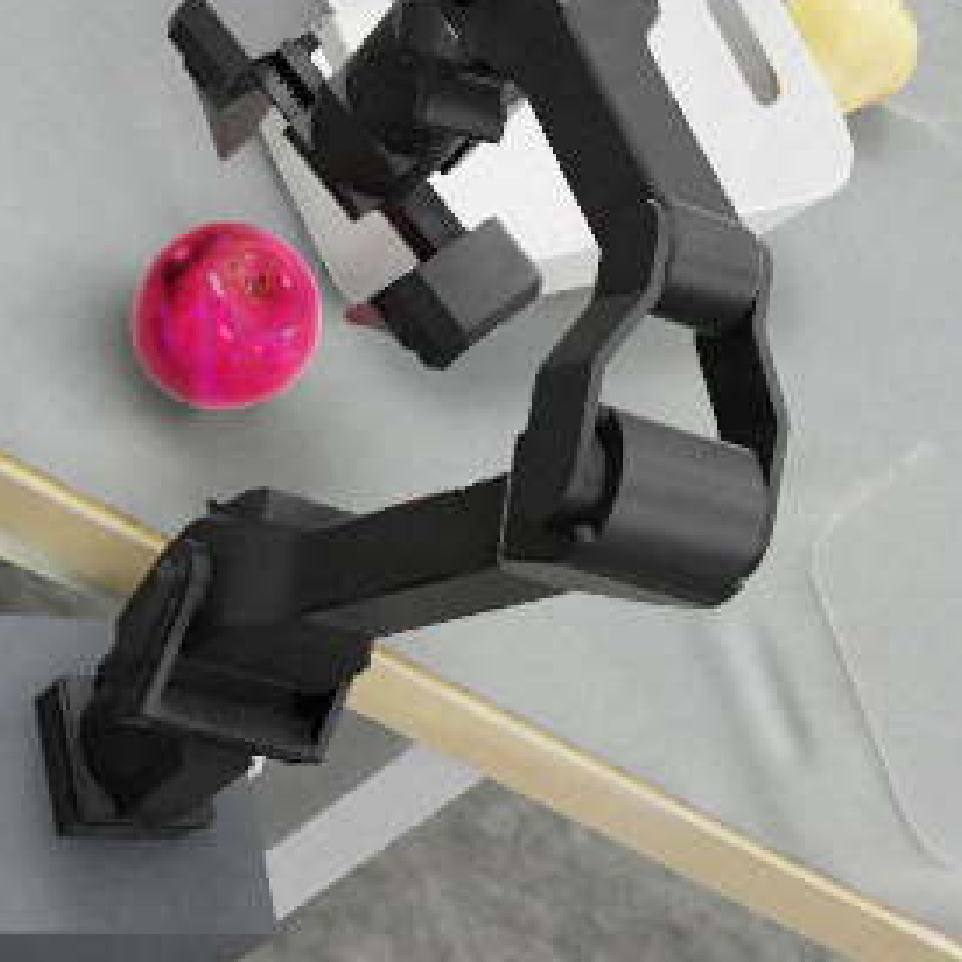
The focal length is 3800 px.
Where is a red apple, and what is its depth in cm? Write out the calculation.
Location: (246, 309)
Edge pixels: (132, 314), (320, 314)
Size in the image = 320 - 132 = 188 px
Actual size: about 8.2 cm
Depth = focal length * actual size / size in the image = 3800 * 8.2 / 188 = 165.7 cm
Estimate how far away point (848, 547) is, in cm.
189.9
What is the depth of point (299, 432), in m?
1.726
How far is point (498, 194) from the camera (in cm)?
187.3
